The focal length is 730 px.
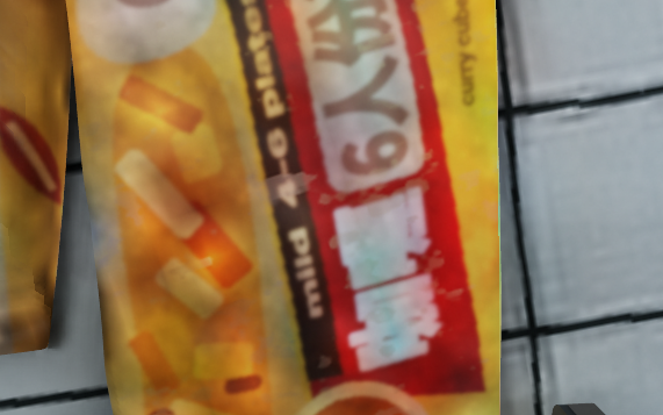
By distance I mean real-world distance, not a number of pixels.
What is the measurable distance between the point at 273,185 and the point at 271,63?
2.1 cm

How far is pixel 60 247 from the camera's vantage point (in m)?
0.15

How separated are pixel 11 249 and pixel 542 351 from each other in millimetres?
108

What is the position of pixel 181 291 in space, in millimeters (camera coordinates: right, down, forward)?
(-27, 15, 130)

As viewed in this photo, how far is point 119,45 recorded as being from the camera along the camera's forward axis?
125 millimetres

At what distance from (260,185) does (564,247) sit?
0.220 ft

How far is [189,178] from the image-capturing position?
0.13 metres

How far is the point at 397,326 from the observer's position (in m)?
0.13

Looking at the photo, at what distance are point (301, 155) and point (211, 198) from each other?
0.057 feet

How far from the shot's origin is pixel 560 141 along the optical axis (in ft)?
0.49

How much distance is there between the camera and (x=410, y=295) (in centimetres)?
13.3

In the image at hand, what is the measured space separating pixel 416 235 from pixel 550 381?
5.1cm

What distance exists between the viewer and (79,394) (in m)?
0.15

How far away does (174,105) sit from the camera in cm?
12.6

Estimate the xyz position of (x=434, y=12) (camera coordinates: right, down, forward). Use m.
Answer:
(0.018, -0.033, 0.125)

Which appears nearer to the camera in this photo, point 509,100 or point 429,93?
point 429,93

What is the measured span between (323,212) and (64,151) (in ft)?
0.17

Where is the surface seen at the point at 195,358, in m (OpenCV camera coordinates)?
(-0.024, 0.027, 0.131)

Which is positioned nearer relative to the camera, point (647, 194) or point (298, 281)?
point (298, 281)

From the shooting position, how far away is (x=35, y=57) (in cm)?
12.9

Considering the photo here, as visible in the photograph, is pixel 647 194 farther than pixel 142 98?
Yes
